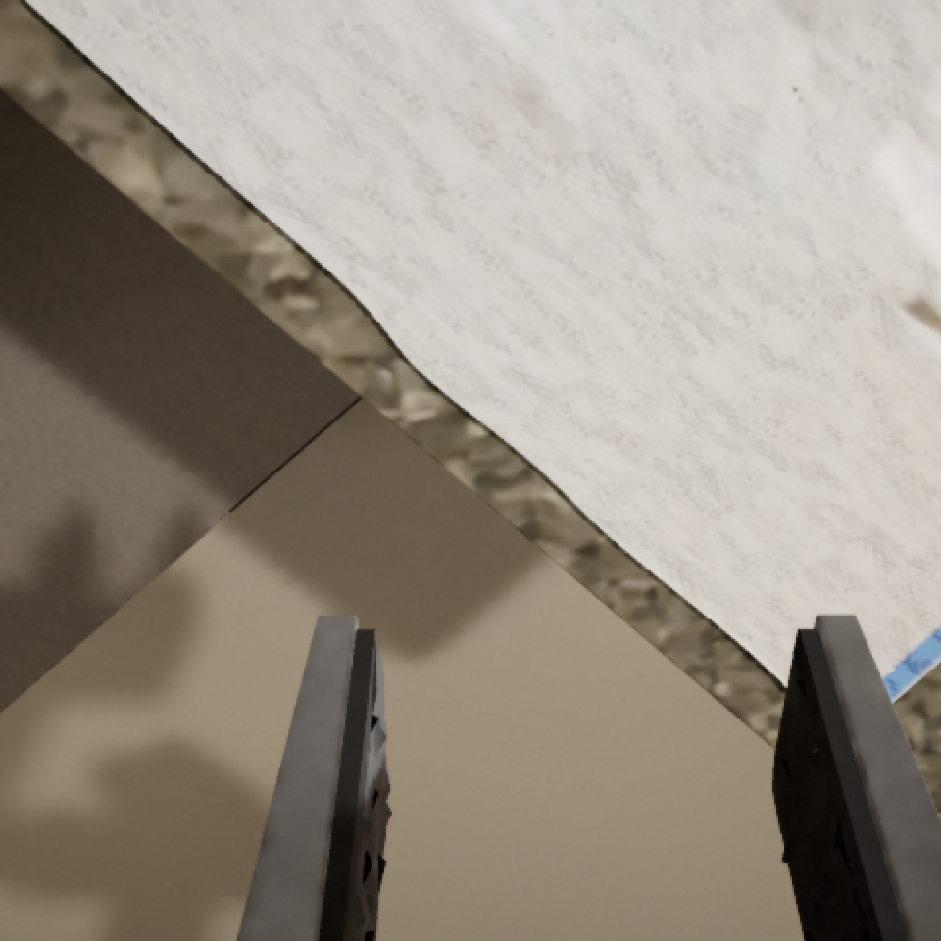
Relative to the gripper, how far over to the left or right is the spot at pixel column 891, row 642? right: 6.9cm
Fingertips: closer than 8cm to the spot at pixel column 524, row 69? nope
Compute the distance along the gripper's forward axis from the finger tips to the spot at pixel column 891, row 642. 9.9cm
